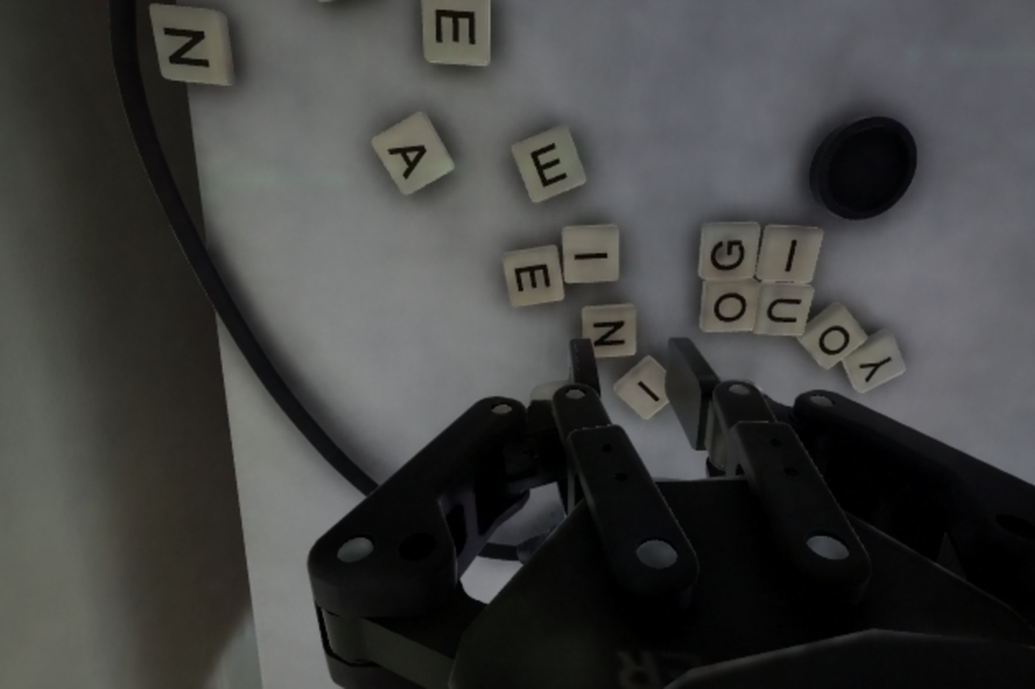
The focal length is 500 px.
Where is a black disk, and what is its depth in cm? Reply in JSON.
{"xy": [843, 171], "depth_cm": 16.1}
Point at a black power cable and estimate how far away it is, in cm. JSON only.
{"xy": [145, 130], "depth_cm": 14.8}
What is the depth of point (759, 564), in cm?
7.8
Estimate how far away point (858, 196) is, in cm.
16.4
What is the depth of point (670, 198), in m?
0.166
